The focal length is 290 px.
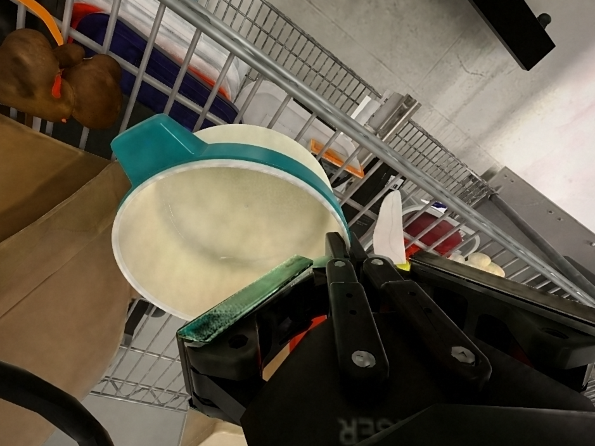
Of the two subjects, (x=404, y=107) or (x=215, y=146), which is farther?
(x=404, y=107)

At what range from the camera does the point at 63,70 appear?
15.4 cm

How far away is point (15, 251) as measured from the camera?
114 mm

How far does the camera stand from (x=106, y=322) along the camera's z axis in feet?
0.86

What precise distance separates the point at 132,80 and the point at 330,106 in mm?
454

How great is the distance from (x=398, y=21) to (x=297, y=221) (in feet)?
2.66

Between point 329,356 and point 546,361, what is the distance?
0.202 ft

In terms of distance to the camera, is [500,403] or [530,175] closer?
[500,403]

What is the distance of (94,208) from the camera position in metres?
0.16

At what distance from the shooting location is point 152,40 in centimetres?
15.6

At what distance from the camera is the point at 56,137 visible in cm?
53.6

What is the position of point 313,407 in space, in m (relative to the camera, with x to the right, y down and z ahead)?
(0.004, 0.043, 0.066)

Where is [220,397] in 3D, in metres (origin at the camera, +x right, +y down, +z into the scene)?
(-0.022, 0.050, 0.081)

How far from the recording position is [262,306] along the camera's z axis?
3.91 inches

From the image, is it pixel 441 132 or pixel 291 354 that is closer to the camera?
pixel 291 354

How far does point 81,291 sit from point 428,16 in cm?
95.2

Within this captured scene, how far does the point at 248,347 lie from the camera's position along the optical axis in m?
0.08
